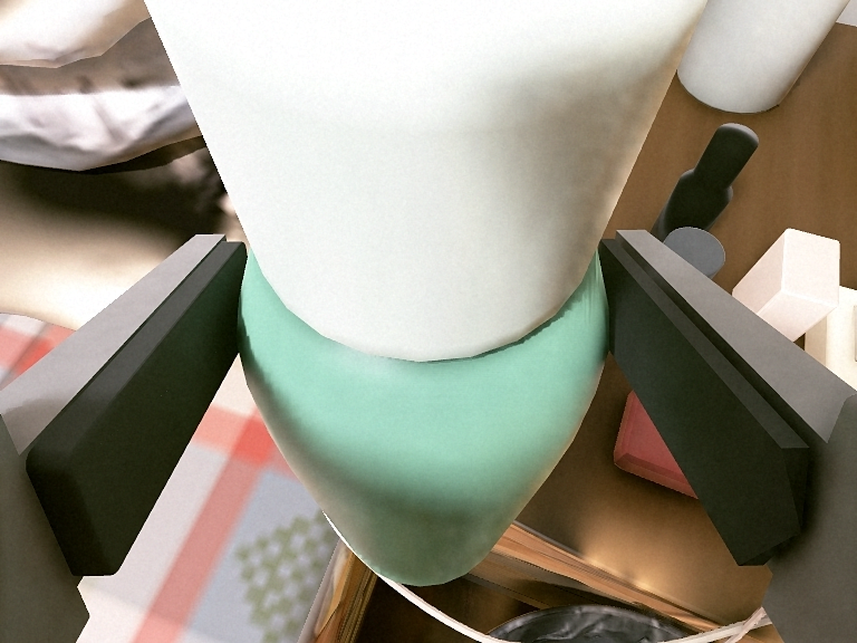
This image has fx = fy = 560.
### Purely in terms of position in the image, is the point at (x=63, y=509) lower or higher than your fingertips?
In the image, the point at (x=63, y=509) appears lower than the fingertips.

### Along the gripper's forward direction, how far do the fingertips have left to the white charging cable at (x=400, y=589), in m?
Roughly 0.116 m ahead of the tips.

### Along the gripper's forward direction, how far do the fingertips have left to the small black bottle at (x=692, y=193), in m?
Roughly 0.220 m ahead of the tips.

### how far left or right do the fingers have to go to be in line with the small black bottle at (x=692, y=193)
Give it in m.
Approximately 0.146 m to the right.

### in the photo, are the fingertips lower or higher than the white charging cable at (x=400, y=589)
In the photo, the fingertips appear higher than the white charging cable at (x=400, y=589).

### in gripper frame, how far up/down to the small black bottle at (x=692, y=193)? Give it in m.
The TCP, moving up or down in the gripper frame to center on the small black bottle at (x=692, y=193), needs to go 0.046 m down.

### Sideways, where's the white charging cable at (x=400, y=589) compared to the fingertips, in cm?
For the white charging cable at (x=400, y=589): 1.2 cm to the left.

